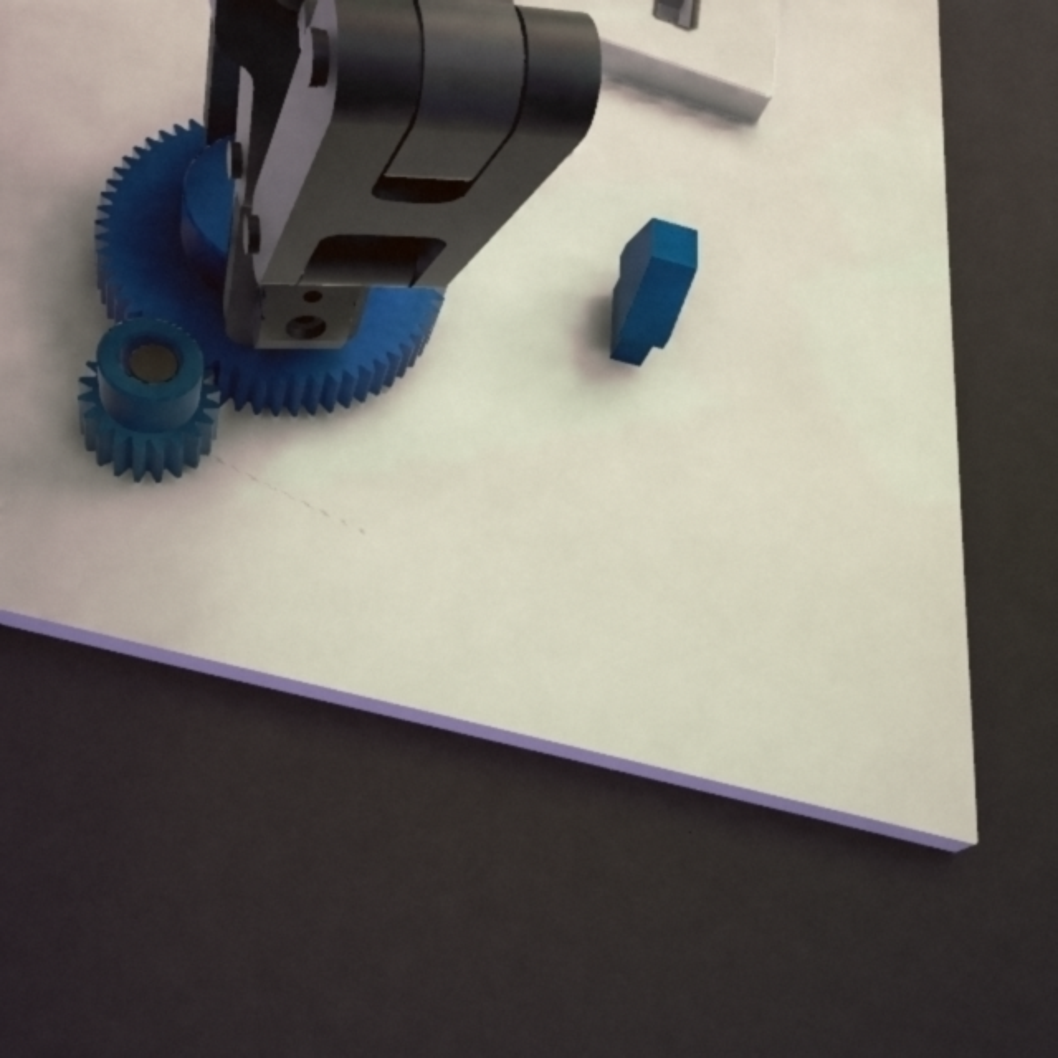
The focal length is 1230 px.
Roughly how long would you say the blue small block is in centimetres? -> 2.9 centimeters.
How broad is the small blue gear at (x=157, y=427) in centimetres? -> 2.2 centimeters.
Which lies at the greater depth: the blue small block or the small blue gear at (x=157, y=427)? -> The blue small block.
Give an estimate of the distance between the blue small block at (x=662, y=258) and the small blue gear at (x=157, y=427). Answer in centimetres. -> 9.3 centimeters.
